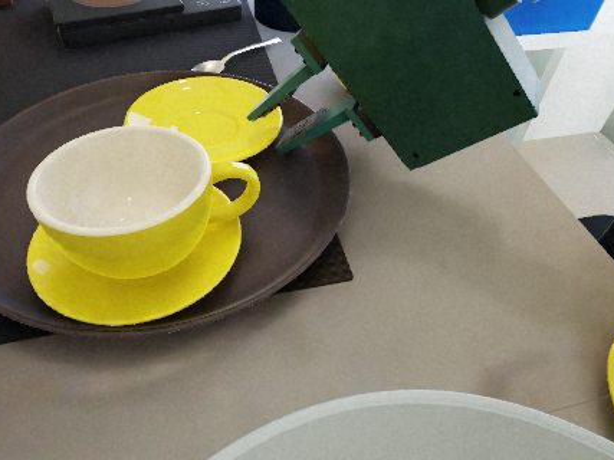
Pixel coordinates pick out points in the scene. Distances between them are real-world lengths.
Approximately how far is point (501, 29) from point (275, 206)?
179 millimetres

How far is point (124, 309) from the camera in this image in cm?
25.4

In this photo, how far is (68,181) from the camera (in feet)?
0.892

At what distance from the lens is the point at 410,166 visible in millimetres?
318

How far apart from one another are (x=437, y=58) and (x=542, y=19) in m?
1.197

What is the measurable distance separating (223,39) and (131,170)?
283 mm

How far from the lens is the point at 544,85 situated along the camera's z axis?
1.417 m

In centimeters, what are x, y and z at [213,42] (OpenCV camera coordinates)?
(-10.4, -20.8, 51.3)

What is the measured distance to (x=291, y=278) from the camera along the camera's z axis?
0.273m

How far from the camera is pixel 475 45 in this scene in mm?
250

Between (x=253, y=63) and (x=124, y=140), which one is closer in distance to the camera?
(x=124, y=140)

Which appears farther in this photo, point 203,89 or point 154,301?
point 203,89

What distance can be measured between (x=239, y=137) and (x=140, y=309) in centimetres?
17.5

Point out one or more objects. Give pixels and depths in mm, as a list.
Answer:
- silver spoon (206, 66): 467 mm
- yellow cup (131, 197): 302 mm

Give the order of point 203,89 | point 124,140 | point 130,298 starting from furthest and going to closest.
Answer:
point 203,89
point 124,140
point 130,298

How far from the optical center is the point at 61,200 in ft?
0.874

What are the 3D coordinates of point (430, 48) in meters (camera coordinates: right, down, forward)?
(0.069, -0.102, 0.259)

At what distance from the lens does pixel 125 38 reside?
1.647 feet
